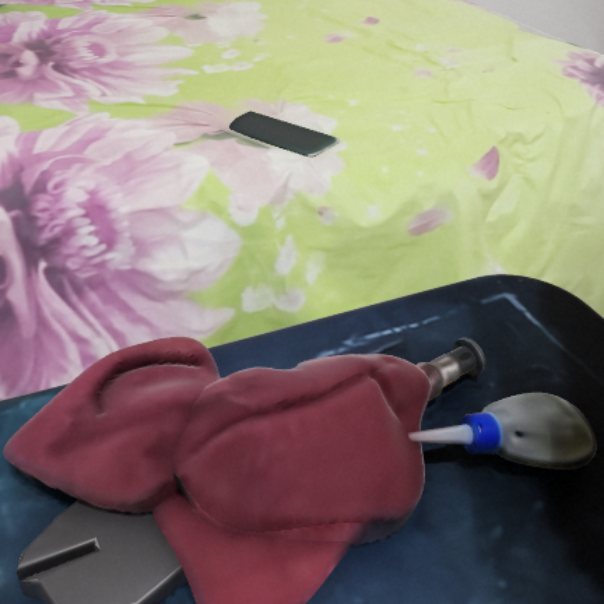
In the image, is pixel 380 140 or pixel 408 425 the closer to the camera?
pixel 408 425

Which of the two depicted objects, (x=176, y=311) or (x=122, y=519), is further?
(x=176, y=311)

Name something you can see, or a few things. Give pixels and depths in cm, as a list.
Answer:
- small bottle [564,429]: 27.3 cm
- dark grey slab [92,573]: 23.4 cm
- maroon rag [243,453]: 22.9 cm
- flat black slab [263,127]: 90.1 cm

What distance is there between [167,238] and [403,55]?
60.8 cm

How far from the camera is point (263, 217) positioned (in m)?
0.79

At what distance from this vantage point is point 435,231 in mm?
892

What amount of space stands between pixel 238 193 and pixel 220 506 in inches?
22.66

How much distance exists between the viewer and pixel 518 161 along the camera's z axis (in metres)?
0.93

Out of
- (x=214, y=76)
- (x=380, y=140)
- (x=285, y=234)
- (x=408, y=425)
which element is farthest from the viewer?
(x=214, y=76)

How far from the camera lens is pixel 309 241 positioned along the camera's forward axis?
2.699 ft

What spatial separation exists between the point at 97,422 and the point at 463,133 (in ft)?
2.51

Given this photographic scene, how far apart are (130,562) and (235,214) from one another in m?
0.57

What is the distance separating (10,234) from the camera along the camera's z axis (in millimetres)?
712

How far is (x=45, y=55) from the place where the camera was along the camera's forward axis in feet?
3.49

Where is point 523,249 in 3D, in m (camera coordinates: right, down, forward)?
(0.335, -0.079, 1.002)

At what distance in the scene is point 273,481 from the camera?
0.23m

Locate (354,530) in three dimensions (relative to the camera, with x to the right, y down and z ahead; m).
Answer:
(0.019, 0.083, 0.247)

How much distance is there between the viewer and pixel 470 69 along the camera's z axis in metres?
1.08
